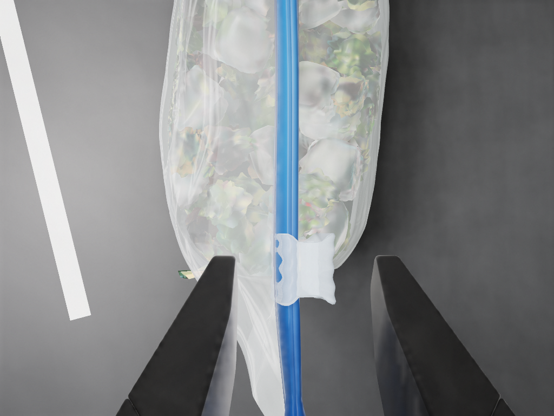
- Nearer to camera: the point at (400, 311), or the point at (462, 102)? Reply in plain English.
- In the comparison between the point at (400, 311) and the point at (462, 102), the closer to the camera is the point at (400, 311).
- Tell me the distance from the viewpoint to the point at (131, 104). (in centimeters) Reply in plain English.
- The z-distance from the camera to the point at (131, 104) is 27.0 cm.
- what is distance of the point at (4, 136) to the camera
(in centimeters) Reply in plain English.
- The estimated depth of the point at (4, 136) from the camera is 27.0 cm.
